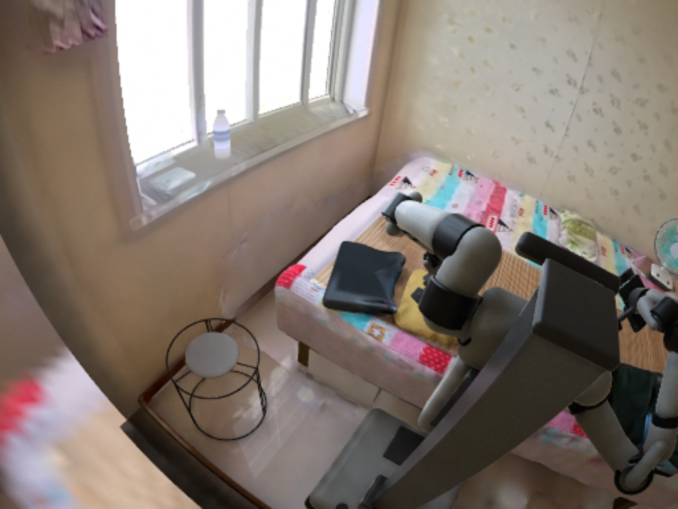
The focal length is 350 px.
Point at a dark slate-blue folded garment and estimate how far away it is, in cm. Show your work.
Pixel: (356, 273)
Edges: (331, 273), (394, 285)
Size in pixels = √((394 − 331)² + (285 − 273)²) = 64 px
Real size ≈ 23.5 cm
Depth = focal length × real size ÷ size in pixels = 350 × 23.5 ÷ 64 = 128.5 cm
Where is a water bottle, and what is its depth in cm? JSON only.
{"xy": [220, 130], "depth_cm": 120.7}
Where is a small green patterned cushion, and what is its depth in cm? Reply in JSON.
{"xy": [580, 228], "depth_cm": 171.6}
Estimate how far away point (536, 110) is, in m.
1.727
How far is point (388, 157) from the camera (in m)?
2.464
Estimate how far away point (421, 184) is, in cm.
191.7
